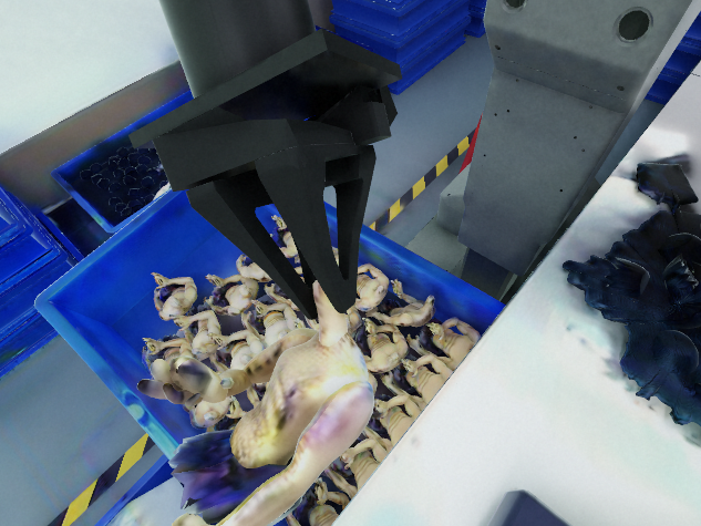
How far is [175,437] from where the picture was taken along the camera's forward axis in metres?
0.49

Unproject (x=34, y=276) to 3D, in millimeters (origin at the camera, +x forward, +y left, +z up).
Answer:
(1124, 921, -43)

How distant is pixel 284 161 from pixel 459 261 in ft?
3.16

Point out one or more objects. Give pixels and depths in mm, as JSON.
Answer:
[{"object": "stacked crate", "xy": [24, 246], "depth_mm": 1079}]

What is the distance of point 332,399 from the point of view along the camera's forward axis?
149 mm

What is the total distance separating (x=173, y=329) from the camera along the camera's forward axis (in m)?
0.71

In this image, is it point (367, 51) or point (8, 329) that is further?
point (8, 329)

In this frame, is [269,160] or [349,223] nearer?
[269,160]

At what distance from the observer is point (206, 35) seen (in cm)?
13.6

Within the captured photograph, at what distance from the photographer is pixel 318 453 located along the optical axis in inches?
5.64

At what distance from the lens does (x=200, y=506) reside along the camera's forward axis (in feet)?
0.47

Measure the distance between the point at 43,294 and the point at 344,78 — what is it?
716 mm

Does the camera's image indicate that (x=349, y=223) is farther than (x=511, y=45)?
No

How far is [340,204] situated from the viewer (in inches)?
7.20

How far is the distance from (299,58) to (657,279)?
348 mm

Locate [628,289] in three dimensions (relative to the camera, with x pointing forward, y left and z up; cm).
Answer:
(29.4, -23.6, -2.3)

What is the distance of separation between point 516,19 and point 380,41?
1.55 meters

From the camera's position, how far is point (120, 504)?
869 millimetres
